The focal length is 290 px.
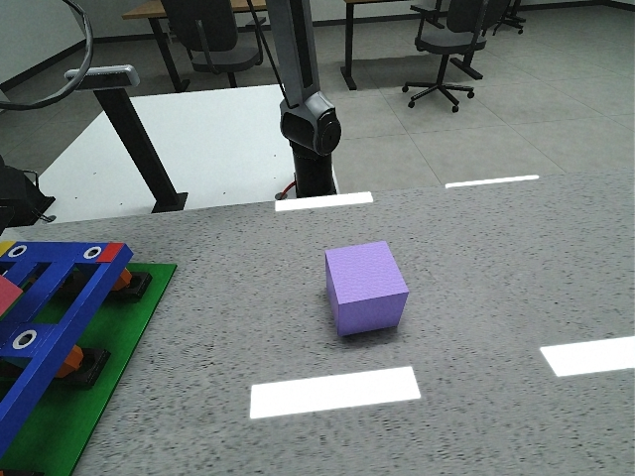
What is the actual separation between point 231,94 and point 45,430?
988mm

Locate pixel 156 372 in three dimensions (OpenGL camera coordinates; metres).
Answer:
(-0.144, -0.120, -0.258)

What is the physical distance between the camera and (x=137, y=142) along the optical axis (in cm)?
47.1

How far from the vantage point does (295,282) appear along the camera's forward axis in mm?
318

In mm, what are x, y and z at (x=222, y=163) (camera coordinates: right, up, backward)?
(-224, 177, -679)

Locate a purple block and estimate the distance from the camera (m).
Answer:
[364, 277], 0.246 m

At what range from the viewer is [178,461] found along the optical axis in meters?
0.212

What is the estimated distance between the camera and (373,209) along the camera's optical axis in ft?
1.293

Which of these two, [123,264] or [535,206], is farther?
[535,206]

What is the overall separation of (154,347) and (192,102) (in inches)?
35.51

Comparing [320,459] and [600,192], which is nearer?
[320,459]

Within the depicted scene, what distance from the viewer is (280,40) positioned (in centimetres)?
38.1

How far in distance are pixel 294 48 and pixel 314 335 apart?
355 millimetres

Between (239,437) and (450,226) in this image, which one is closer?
(239,437)

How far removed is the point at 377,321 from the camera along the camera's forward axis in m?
0.264

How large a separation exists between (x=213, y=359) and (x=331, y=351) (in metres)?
0.108

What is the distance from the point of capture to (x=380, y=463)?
20.6 cm

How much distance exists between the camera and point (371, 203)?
0.403m
